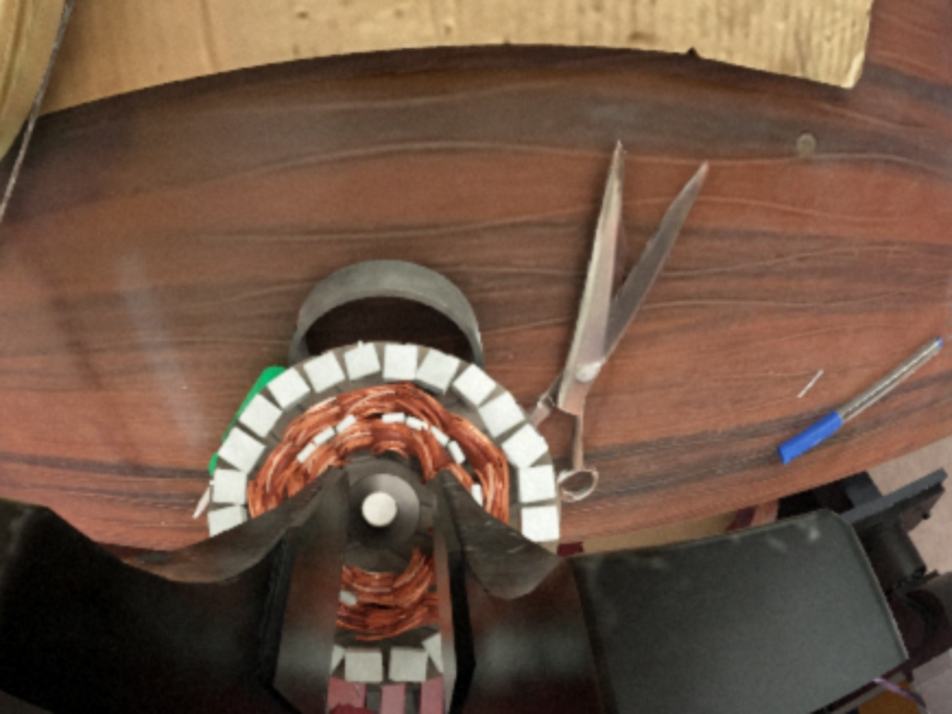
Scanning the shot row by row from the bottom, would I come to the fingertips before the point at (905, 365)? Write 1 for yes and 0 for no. 1.
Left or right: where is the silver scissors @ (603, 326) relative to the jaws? Relative to my fingers, the silver scissors @ (603, 326) is on my right.
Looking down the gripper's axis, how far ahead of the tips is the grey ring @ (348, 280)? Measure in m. The along-axis distance from the fingertips to the grey ring @ (348, 280) works out to 0.062 metres.
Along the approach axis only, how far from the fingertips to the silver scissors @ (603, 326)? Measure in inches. Along the tool axis, the silver scissors @ (603, 326) sits beyond the tool tip by 2.7 inches.
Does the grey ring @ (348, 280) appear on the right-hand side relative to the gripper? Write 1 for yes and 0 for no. 0
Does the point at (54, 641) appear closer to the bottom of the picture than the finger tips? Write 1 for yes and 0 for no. 1.
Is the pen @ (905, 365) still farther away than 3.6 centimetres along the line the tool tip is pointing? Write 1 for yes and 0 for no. 1
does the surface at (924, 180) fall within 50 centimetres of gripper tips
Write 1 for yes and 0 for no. 1
